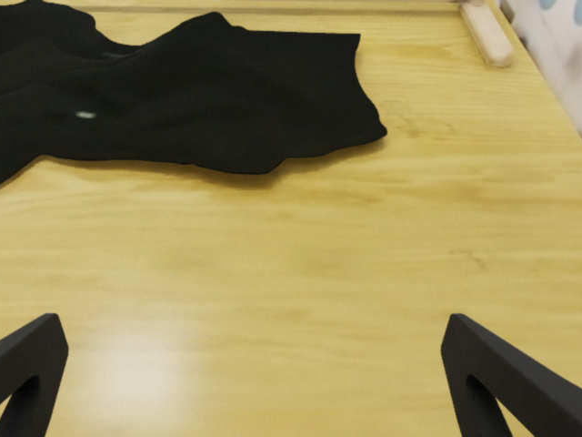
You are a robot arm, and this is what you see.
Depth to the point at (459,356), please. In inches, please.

Around 4.3 inches.

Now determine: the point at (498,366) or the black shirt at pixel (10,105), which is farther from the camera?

the black shirt at pixel (10,105)

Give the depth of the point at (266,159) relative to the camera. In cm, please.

The point at (266,159) sits about 32.1 centimetres away.

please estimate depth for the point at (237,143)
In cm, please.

That's 32.9 centimetres.

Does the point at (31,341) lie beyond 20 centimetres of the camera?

No

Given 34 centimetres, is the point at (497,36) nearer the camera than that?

No

